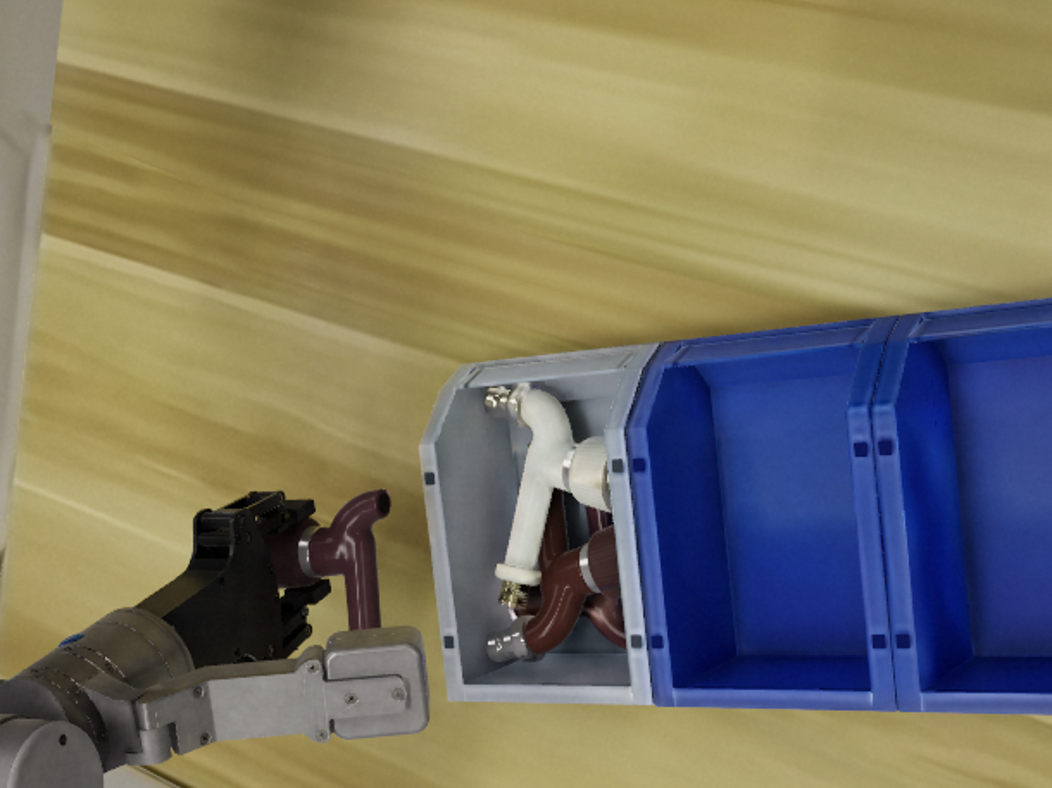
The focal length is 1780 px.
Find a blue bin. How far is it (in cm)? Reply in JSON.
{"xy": [995, 533], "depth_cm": 84.9}
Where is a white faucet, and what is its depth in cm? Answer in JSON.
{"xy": [557, 454], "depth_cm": 93.4}
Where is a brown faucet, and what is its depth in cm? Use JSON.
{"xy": [566, 588], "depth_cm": 94.1}
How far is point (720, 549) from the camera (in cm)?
92.6
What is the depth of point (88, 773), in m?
0.72
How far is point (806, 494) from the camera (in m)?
0.90
